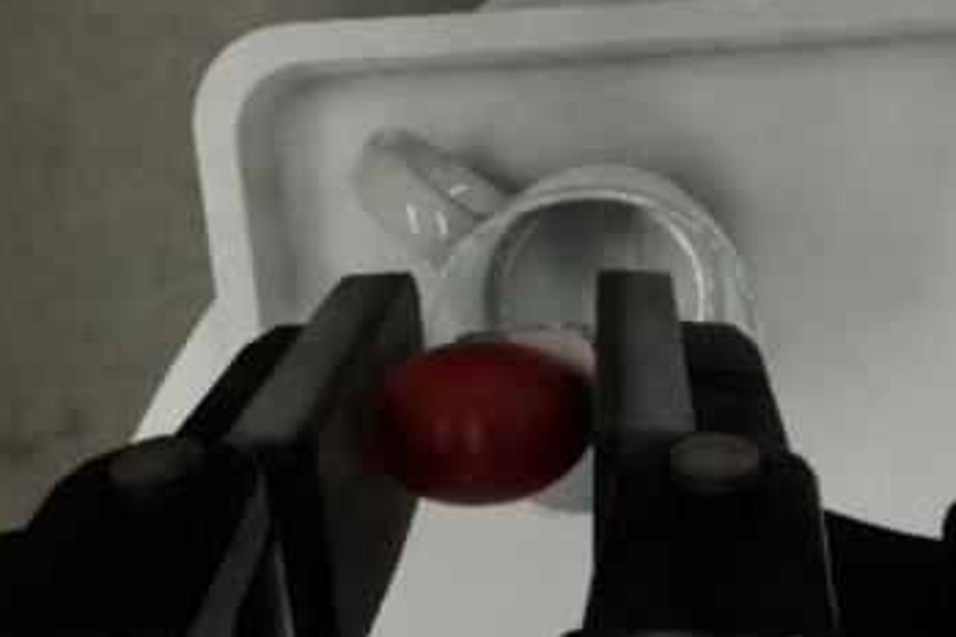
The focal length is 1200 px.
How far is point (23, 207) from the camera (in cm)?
111.6
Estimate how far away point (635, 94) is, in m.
0.36
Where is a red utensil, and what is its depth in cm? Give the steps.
Position in the image: (520, 435)
Opposite edges: (482, 332), (482, 507)
Size in pixels = 507 − 332 = 175 px
True size ≈ 1.3 cm
Depth = focal length × true size ÷ size in pixels = 1200 × 1.3 ÷ 175 = 8.9 cm
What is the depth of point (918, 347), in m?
0.38
